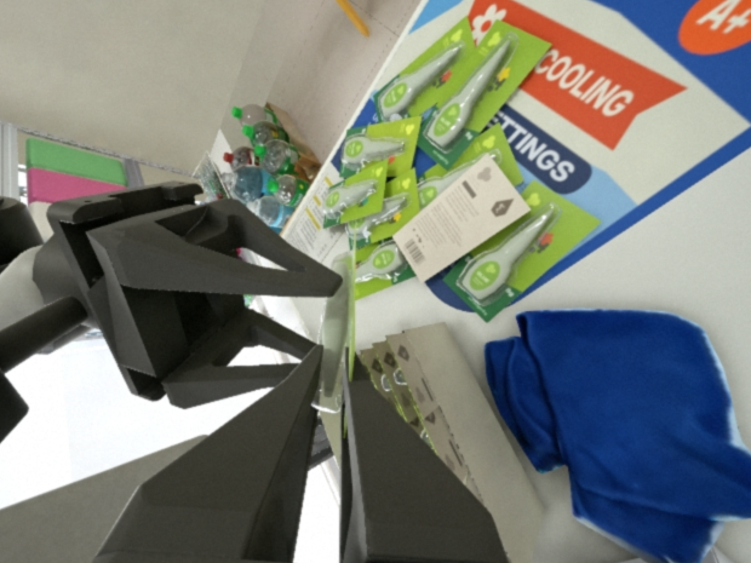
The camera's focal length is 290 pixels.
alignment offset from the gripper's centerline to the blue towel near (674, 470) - Right: 19.0 cm; down: 8.7 cm.
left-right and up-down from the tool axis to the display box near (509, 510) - Right: 12.4 cm; down: 16.2 cm.
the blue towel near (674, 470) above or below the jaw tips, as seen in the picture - Below.
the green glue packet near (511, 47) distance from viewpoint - 24.1 cm.
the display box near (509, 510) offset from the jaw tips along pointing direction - 1.9 cm.
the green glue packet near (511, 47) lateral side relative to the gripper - Right.
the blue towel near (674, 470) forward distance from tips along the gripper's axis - 0.9 cm.
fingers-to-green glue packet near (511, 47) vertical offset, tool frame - Up: 13.8 cm.
